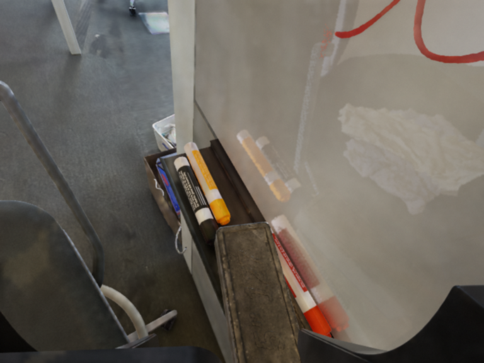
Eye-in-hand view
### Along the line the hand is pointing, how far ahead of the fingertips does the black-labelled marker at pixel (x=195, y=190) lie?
181 mm

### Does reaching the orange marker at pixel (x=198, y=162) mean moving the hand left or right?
left

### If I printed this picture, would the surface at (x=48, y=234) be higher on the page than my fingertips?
yes

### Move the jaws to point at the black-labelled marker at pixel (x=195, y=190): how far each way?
left 37 mm; up 13 mm

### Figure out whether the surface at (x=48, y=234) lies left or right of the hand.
left

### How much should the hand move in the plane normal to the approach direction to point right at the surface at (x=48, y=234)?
left 269 mm; down 85 mm

